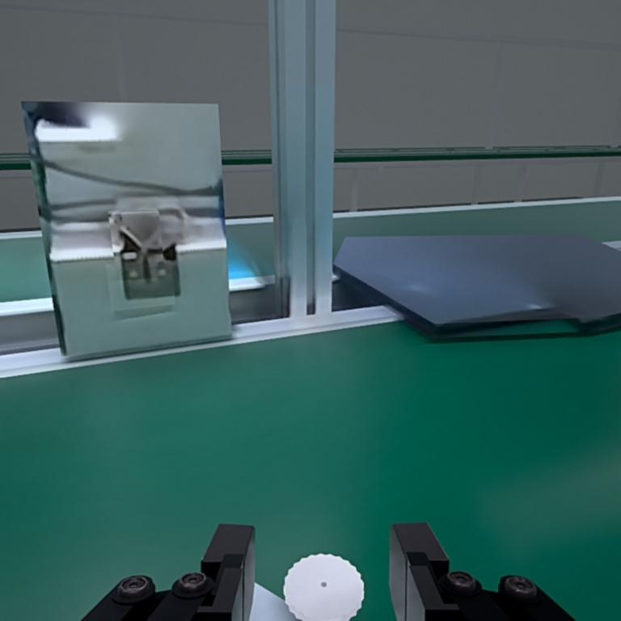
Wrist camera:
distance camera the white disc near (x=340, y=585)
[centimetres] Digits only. 13.1
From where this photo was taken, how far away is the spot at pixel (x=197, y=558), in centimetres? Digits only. 20.3
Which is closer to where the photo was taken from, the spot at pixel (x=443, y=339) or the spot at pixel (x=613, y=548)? spot at pixel (x=613, y=548)
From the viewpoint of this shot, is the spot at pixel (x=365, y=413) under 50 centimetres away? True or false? true
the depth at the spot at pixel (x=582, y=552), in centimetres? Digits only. 20.6
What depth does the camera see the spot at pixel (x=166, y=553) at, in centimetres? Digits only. 20.6
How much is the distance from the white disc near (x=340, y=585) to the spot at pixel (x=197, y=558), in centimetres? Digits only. 9.4
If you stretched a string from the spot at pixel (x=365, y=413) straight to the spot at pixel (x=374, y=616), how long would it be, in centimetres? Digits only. 13.6
